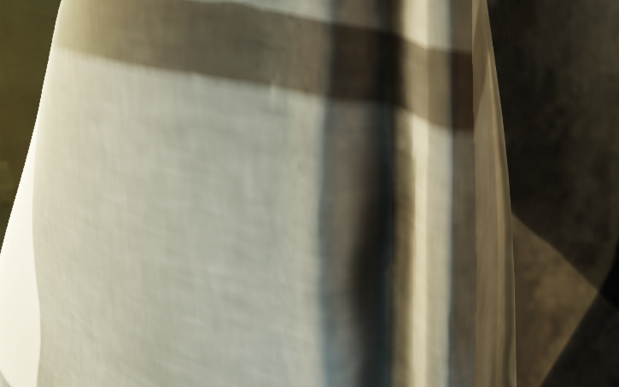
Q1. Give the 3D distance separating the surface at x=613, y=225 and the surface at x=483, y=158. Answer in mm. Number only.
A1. 82

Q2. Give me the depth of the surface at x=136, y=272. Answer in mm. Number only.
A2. 101

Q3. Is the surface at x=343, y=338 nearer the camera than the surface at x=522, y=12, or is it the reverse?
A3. surface at x=343, y=338

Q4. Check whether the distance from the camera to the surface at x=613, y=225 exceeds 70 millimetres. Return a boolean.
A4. true

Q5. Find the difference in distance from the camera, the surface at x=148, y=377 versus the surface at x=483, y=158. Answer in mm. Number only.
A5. 28

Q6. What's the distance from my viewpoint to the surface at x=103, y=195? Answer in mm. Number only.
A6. 100

